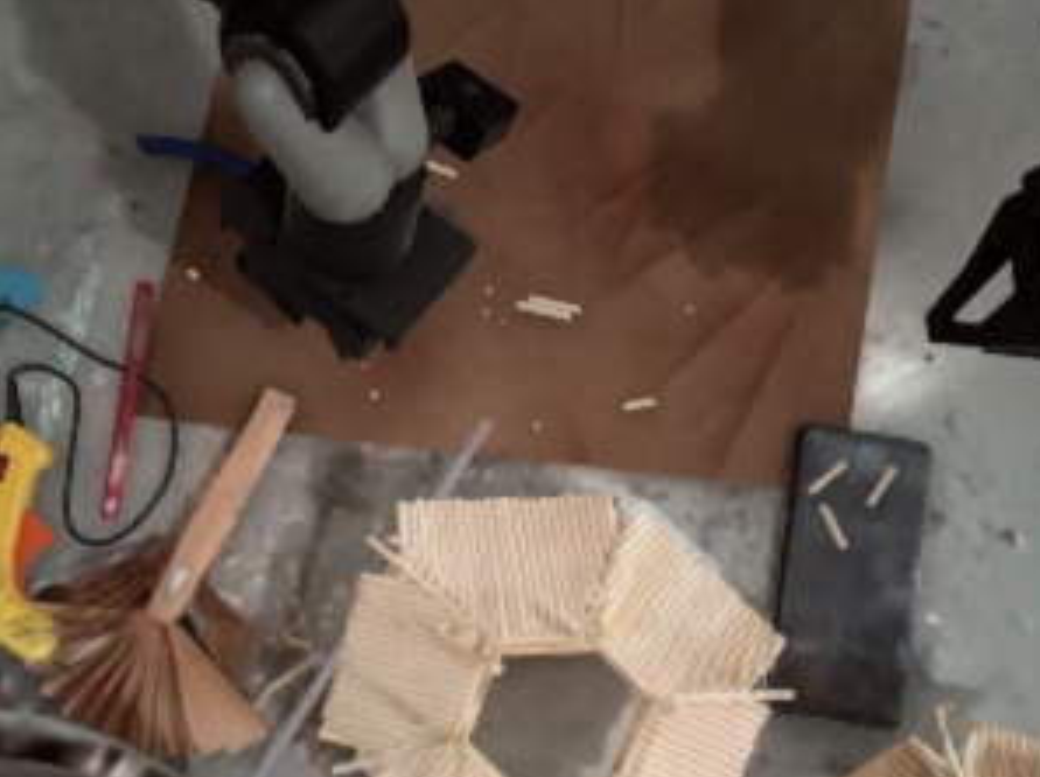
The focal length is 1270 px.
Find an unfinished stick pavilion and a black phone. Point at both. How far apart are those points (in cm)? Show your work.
Unfinished stick pavilion: at (516, 572), depth ≈ 62.2 cm
Black phone: at (859, 621), depth ≈ 72.2 cm
Offset in the image plane ≈ 20.8 cm
Depth offset = 72.2 − 62.2 = 10.0 cm
Straight-line distance = √(offset in the image plane² + depth offset²) = √(20.8² + 10.0²) = 23.1 cm
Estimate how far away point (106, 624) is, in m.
0.716
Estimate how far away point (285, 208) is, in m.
0.564
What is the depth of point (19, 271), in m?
0.748
